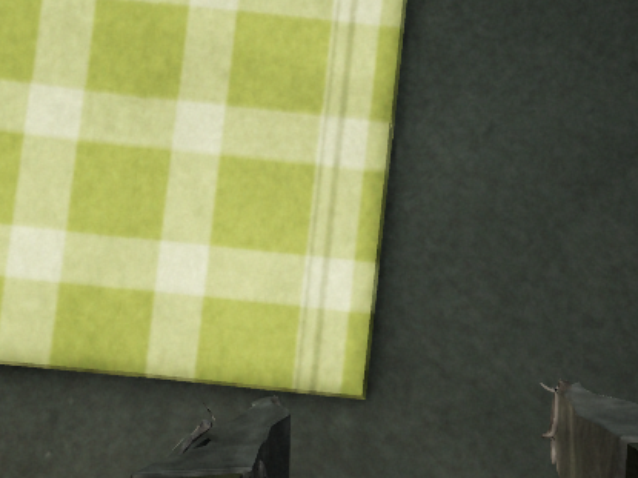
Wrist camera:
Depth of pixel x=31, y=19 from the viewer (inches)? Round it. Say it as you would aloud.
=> eleven inches
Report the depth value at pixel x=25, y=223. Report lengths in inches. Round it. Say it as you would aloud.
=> eleven inches
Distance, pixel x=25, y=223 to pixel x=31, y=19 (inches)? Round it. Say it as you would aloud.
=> two inches
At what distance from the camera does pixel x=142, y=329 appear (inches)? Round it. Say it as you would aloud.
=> eleven inches
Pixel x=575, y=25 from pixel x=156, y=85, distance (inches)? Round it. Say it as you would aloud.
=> five inches
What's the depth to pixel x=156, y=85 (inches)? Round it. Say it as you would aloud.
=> eleven inches
